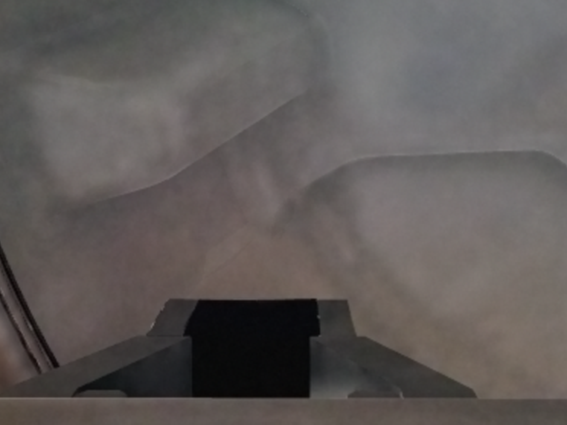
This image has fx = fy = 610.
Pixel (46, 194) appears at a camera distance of 10.4 centimeters.
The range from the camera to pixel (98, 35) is 10.4 centimeters.
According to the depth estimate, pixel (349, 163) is 16.4 centimeters from the camera.
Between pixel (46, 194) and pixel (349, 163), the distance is 8.4 centimeters.
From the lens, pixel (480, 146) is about 13.1 centimeters away.
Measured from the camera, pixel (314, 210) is 17.6 centimeters away.
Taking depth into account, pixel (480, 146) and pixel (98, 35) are 8.2 centimeters apart.
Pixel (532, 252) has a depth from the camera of 15.5 centimeters.
